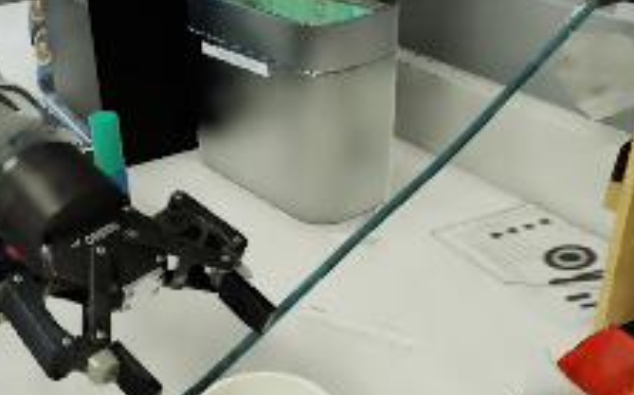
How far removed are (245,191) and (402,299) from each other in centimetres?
25.8

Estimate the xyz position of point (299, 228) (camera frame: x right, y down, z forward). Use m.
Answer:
(-0.020, 0.032, 0.894)

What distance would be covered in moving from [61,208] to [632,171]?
418mm

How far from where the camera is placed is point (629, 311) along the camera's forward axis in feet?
2.443

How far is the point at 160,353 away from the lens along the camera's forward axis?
71.0 centimetres

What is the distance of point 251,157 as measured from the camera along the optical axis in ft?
3.076

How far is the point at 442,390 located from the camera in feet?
2.226

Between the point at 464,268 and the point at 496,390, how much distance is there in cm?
17.0

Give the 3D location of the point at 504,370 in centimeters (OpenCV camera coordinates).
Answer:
(14.2, 13.5, 70.1)

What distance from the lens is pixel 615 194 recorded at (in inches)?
28.17

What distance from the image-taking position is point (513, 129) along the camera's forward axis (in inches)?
36.52

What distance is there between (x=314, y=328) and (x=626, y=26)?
1.257 feet

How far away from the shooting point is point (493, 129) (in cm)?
95.1

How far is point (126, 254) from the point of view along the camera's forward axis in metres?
0.490

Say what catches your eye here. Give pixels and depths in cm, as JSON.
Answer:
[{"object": "black coffeemaker", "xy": [129, 61], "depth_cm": 96.7}, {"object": "grey bin", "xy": [297, 44], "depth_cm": 81.6}]
